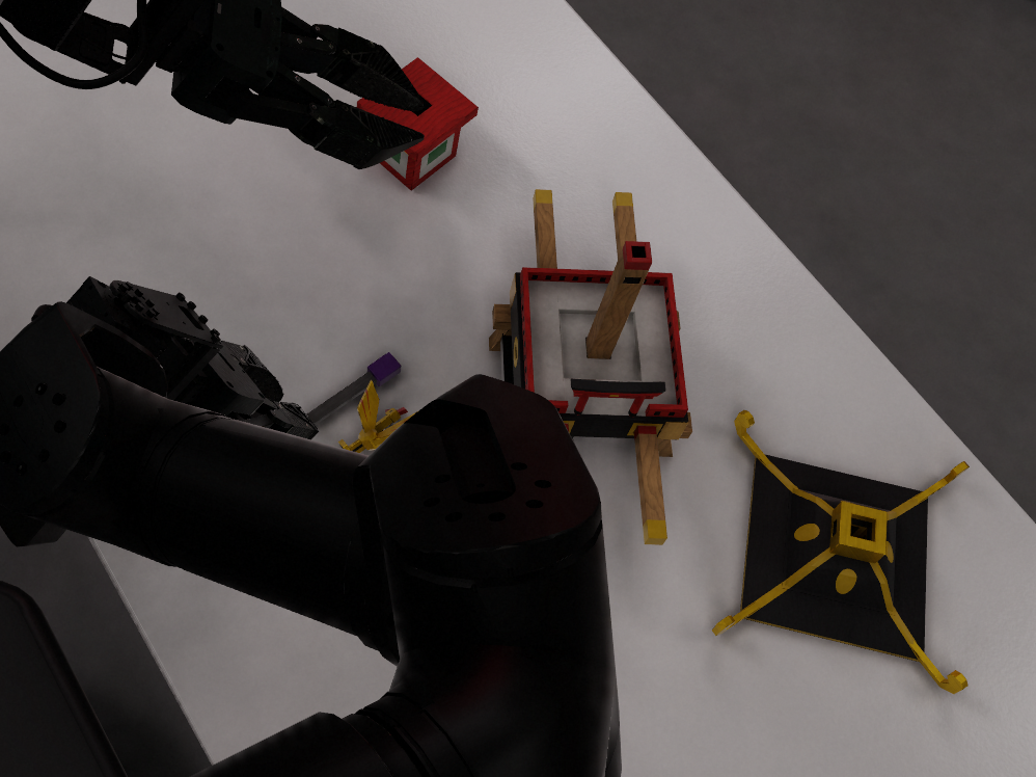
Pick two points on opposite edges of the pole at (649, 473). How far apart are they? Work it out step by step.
Real size ≈ 8.4 cm
Endpoints: (645, 426), (656, 545)
Apparent size = sqrt((656 - 645)^2 + (545 - 426)^2) = 120 px
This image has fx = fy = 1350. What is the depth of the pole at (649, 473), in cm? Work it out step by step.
Depth = focal length * real size / apparent size = 1350 * 8.4 / 120 = 94.5 cm
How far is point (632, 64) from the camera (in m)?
2.257
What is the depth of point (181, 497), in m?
0.607
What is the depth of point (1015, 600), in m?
0.967
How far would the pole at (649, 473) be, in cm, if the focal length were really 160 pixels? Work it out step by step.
Depth = focal length * real size / apparent size = 160 * 8.4 / 120 = 11.2 cm
